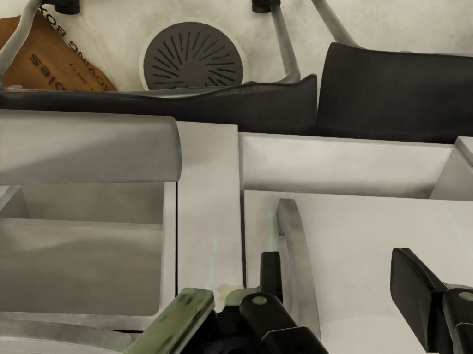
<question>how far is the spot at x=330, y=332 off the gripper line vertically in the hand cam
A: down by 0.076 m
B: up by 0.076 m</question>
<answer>A</answer>
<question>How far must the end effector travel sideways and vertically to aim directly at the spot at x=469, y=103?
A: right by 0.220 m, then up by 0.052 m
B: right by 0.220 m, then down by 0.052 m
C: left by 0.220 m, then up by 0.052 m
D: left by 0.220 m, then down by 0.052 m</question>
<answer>A</answer>
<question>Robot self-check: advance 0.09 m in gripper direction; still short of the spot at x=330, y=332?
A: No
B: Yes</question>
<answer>A</answer>
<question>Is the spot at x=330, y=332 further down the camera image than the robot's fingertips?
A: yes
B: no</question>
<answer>A</answer>
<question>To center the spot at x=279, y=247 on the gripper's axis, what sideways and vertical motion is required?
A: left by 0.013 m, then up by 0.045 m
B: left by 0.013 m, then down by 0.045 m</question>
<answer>B</answer>
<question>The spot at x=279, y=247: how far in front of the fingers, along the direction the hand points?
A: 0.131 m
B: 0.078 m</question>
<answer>A</answer>
